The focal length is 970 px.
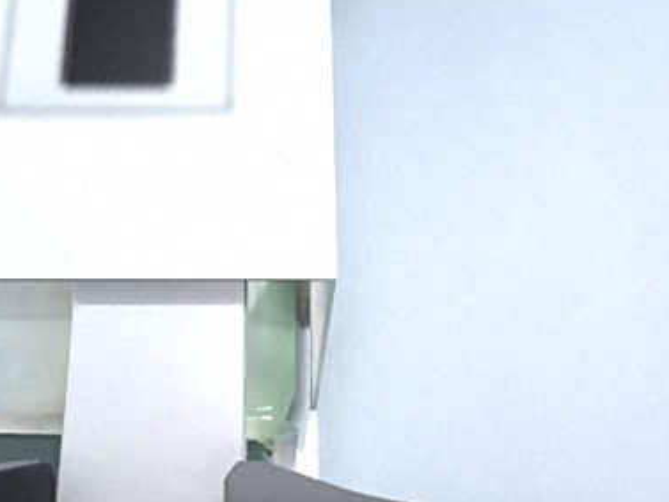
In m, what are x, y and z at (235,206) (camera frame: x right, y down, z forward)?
(-0.009, -0.004, 0.088)

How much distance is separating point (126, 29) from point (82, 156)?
0.048 ft

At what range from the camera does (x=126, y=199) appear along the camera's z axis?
0.087 m

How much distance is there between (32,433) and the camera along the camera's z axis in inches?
3.47

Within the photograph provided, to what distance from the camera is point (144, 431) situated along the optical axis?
82 millimetres

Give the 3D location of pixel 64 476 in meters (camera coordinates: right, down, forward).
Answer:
(-0.023, 0.019, 0.080)

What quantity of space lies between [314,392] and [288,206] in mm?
39

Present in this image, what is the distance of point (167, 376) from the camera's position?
84 mm

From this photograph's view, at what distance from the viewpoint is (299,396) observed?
8.9 cm

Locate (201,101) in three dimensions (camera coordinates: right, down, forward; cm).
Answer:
(-1.3, -1.4, 9.2)

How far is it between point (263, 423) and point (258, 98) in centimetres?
3.1

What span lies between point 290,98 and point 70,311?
2.9 centimetres

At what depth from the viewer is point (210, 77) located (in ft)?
0.305

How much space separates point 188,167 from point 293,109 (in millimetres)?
12

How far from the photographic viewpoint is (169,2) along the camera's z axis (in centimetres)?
9.6

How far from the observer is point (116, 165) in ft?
0.291

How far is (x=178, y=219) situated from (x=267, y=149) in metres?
0.011

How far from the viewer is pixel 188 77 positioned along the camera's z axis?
9.3cm
